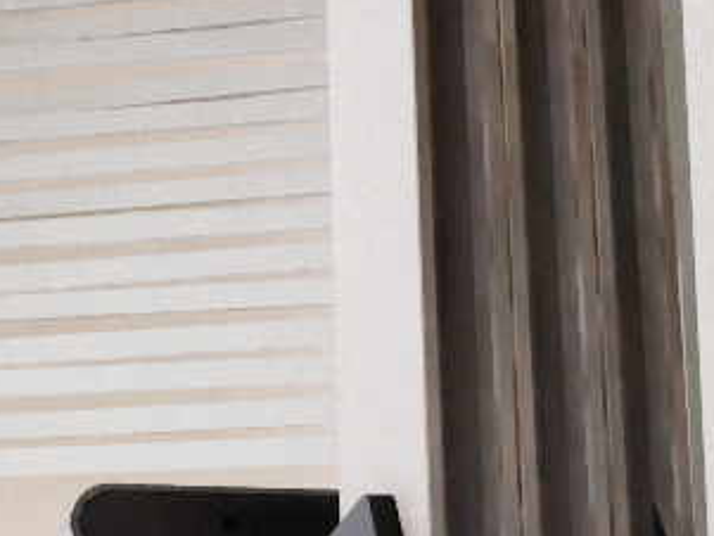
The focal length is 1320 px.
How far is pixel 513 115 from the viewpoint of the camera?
0.911ft

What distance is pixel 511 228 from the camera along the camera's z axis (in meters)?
0.27

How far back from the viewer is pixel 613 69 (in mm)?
307

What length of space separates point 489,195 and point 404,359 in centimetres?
3.8

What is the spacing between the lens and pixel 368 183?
0.28 metres

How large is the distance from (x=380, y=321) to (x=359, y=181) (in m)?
0.03

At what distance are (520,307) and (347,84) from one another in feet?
0.22

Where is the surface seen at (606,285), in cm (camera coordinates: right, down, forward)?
(5.2, 0.4, 27.9)

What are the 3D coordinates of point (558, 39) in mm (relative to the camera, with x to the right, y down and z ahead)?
(44, -50, 297)

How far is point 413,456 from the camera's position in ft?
0.84

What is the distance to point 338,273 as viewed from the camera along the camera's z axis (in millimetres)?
295

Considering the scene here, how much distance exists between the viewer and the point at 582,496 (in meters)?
0.27

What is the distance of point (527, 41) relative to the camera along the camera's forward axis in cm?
29.9

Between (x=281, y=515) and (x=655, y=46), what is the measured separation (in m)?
0.20

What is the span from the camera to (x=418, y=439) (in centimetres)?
25.5

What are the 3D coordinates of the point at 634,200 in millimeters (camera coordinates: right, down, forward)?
(63, -15, 302)
